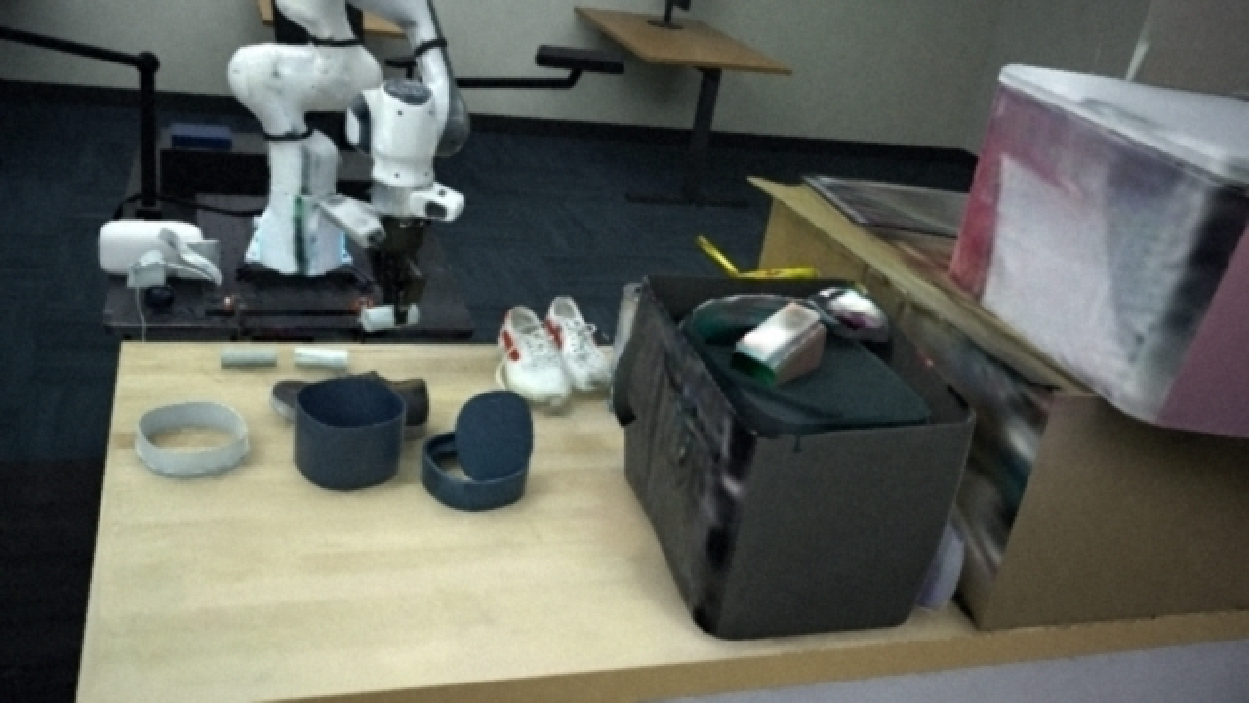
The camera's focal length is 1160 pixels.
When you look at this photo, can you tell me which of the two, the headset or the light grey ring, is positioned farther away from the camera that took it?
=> headset
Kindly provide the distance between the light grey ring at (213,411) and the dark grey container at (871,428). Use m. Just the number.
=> 0.88
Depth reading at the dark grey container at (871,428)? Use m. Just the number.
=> 1.28
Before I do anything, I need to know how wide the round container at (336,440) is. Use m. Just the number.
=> 0.14
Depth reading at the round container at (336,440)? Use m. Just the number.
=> 1.45
